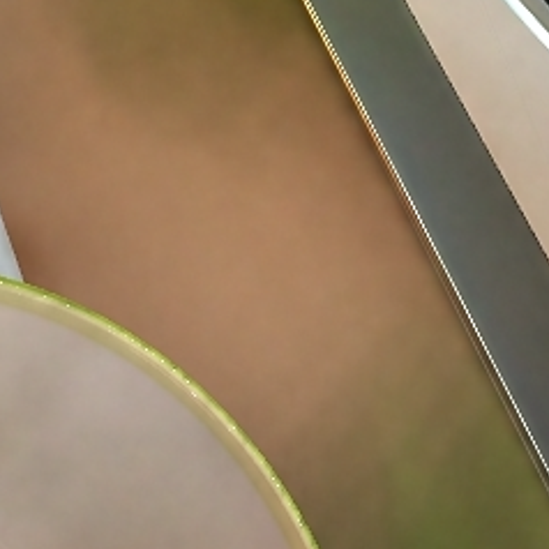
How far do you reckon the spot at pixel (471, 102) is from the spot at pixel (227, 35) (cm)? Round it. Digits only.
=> 5
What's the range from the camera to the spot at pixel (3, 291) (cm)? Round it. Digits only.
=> 17
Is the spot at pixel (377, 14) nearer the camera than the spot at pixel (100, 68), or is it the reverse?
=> spot at pixel (377, 14)
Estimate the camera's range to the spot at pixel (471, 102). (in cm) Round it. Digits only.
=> 24
